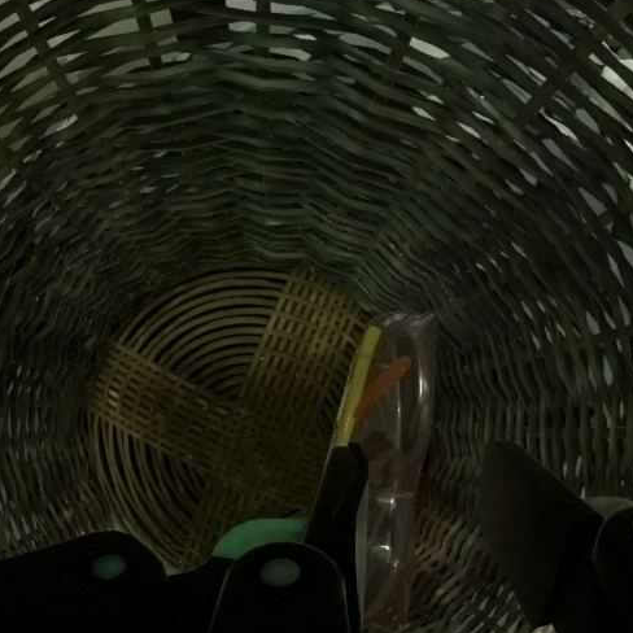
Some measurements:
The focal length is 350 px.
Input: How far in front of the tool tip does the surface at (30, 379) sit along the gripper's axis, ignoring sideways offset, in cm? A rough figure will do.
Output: 2 centimetres
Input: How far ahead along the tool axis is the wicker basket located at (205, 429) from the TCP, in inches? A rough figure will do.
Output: 3 inches
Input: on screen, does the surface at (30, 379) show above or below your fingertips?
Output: above
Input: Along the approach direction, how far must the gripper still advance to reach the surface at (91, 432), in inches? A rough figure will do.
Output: 2 inches
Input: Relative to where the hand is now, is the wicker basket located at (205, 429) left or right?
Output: left
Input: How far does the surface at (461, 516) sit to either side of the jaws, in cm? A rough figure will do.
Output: right: 3 centimetres
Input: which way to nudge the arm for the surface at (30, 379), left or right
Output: left
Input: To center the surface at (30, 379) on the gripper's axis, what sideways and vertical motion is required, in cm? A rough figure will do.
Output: left: 15 centimetres and up: 1 centimetre
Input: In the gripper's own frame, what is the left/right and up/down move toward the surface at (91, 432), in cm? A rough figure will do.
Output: left: 15 centimetres and down: 2 centimetres
